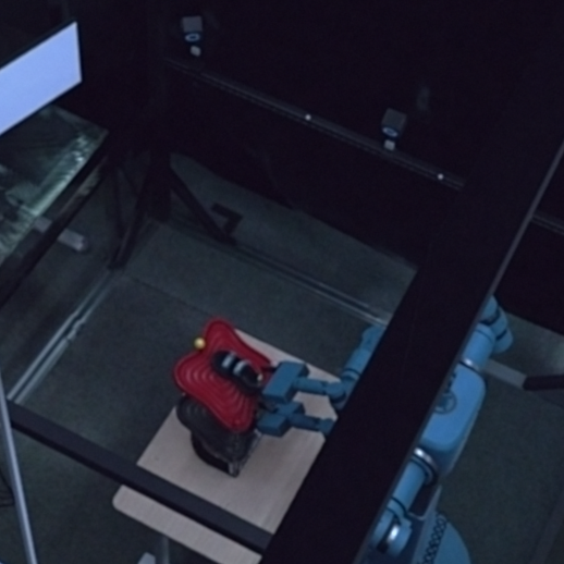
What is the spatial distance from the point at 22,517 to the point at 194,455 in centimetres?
217.6

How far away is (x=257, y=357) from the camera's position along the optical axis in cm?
449.9

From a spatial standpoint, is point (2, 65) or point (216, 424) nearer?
point (216, 424)

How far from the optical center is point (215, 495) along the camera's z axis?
4.58 m

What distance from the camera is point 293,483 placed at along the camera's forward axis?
4.63 metres

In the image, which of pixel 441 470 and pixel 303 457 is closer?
pixel 441 470

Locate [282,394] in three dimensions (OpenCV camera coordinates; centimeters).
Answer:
(0.2, 33.9, 422.6)

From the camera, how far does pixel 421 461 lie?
385.0cm

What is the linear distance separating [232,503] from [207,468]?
5.93 inches

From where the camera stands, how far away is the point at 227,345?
4458mm

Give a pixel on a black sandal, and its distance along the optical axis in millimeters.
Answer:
[233, 368], 4417 millimeters

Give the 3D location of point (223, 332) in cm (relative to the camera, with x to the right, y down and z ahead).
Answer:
(-18.5, 16.1, 446.8)

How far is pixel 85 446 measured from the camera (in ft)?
9.88

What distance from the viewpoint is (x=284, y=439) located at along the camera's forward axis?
4722 millimetres

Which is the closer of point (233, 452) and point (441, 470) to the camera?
point (441, 470)

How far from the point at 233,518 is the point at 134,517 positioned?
1651 mm

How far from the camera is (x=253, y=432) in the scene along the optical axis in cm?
458.7

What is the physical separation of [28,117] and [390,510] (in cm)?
224.6
